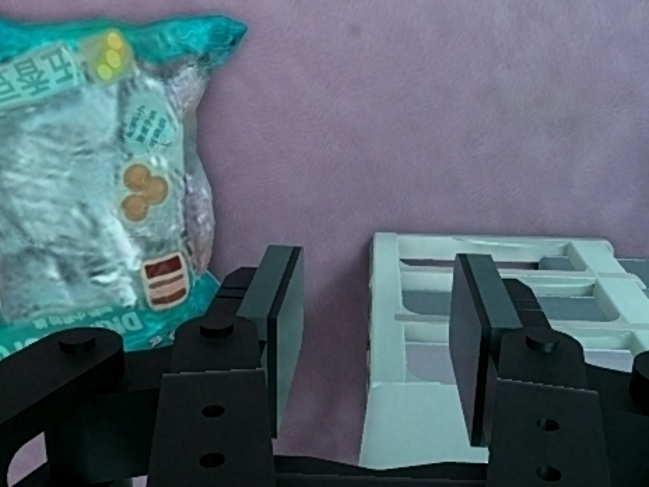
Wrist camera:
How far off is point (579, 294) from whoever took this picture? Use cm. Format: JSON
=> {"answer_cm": 40.6}
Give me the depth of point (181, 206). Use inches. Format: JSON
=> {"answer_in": 17.7}
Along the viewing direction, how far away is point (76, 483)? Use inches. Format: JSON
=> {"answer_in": 4.4}
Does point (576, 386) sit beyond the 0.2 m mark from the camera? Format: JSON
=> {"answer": false}
